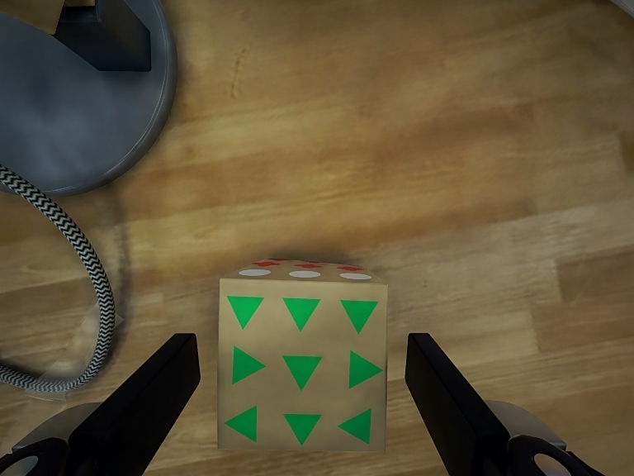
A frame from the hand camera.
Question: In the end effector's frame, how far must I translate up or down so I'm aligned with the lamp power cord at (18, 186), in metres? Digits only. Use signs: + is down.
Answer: -0.065

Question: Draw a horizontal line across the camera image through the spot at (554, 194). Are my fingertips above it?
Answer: no

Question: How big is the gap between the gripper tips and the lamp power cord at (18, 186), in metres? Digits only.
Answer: 0.136

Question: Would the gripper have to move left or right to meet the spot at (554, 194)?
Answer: right

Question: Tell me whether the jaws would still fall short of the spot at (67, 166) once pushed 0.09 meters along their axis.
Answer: no

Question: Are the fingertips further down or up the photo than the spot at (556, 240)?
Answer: down

